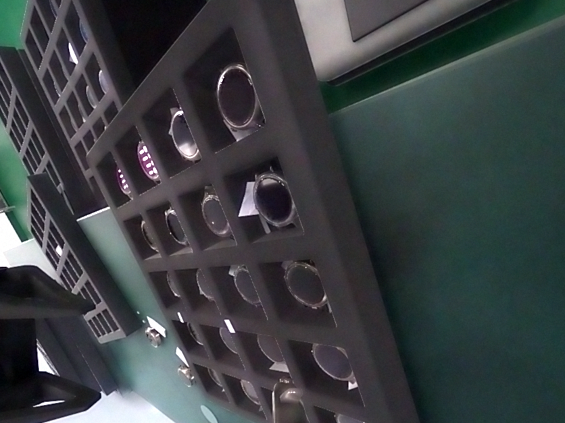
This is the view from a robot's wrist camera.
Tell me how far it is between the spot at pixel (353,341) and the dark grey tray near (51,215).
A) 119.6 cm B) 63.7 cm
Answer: B
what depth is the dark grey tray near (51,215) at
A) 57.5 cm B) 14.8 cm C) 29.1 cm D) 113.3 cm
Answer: A
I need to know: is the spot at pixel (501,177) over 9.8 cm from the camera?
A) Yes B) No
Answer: A
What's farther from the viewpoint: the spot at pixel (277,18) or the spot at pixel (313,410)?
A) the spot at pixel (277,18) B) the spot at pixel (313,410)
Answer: B
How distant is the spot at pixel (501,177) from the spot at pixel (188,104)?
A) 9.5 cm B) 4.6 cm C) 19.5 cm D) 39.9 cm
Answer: C
